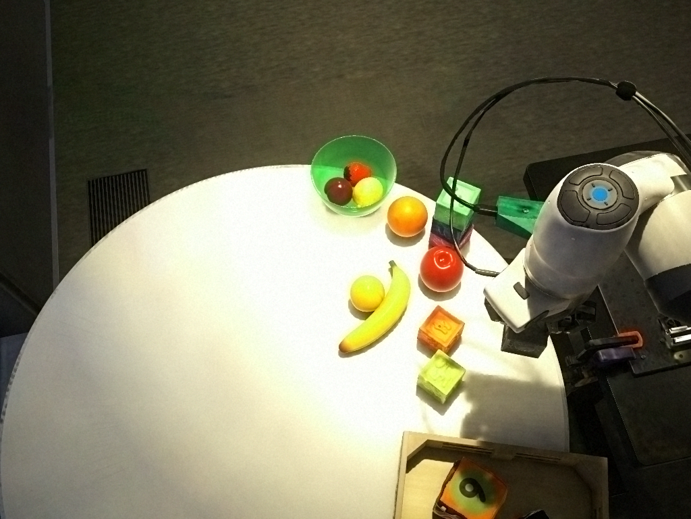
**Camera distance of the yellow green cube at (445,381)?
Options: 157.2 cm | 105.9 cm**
105.9 cm

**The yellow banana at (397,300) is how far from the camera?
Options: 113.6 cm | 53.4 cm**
113.6 cm

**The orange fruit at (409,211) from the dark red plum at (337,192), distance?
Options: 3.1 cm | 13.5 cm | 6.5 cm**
13.5 cm

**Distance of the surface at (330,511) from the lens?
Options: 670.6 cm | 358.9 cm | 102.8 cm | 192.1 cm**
102.8 cm

